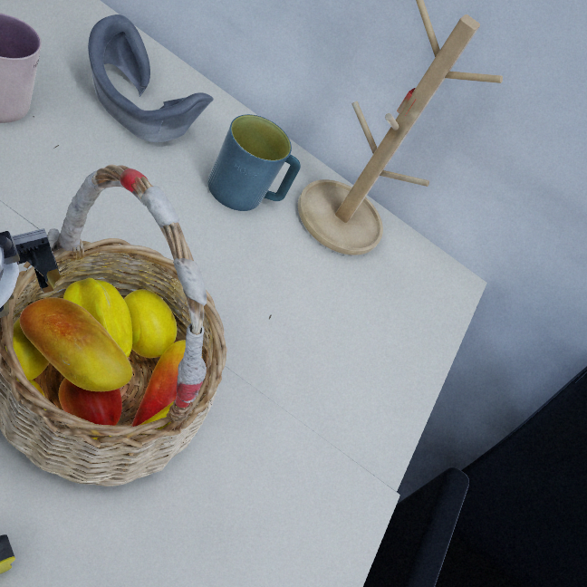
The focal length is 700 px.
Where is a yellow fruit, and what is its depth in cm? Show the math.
Location: (159, 323)
Edges: (147, 289), (157, 356)
Span in the image = √((157 - 147)² + (356 - 289)²) = 68 px
Real span ≈ 6.8 cm
Depth = focal length · real span / span in the image = 700 · 6.8 / 68 = 70.0 cm
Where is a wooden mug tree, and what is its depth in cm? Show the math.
Location: (348, 207)
Edges: (338, 252), (468, 15)
Span in the image = √((468 - 338)² + (252 - 15)²) = 270 px
Real span ≈ 33.8 cm
Depth = focal length · real span / span in the image = 700 · 33.8 / 270 = 87.6 cm
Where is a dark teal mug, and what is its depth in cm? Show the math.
Location: (257, 136)
Edges: (238, 210), (275, 123)
Span in the image = √((275 - 238)² + (210 - 123)²) = 95 px
Real span ≈ 12.0 cm
Depth = focal length · real span / span in the image = 700 · 12.0 / 95 = 88.4 cm
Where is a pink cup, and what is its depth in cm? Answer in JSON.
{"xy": [3, 52], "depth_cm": 82.6}
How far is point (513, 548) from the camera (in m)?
1.143
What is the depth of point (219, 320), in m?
0.643
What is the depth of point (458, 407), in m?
1.199
